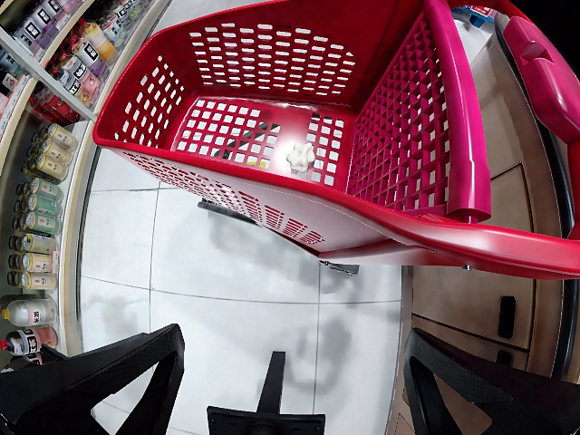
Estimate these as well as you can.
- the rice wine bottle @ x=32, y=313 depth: 49.2 cm
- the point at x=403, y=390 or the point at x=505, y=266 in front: The point at x=505, y=266
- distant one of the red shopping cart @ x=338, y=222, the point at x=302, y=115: The point at x=302, y=115
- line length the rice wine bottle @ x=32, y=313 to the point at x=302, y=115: 111.6 cm
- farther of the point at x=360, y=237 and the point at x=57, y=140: The point at x=57, y=140
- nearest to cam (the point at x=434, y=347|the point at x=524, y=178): The point at x=434, y=347
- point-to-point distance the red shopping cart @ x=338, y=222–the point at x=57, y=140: 114.5 cm
